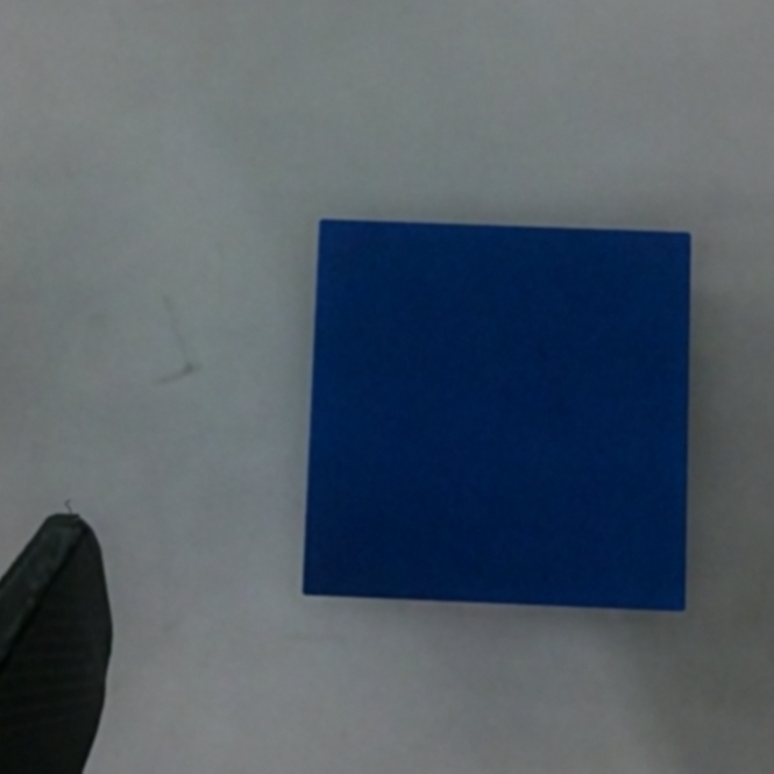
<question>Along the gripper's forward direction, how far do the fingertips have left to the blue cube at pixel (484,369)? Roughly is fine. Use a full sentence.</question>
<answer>Ignoring sideways offset, the blue cube at pixel (484,369) is ahead of the fingertips along the approach axis by 3 cm.</answer>
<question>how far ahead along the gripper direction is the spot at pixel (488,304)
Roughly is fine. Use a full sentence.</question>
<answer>To be level with the spot at pixel (488,304), the gripper must still advance 3 cm.</answer>
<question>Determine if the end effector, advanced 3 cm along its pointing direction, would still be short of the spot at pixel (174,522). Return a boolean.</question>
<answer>true</answer>
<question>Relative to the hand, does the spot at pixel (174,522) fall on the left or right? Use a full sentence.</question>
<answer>With respect to the fingers, the spot at pixel (174,522) is located on the left.</answer>
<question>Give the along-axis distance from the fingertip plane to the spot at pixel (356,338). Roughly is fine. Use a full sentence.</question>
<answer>Moving straight along its axis, the tool tip reaches the level of the spot at pixel (356,338) after 3 cm.</answer>
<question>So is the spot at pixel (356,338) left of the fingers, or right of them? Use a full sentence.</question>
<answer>In the photo, the spot at pixel (356,338) is found to the left of the gripper.</answer>
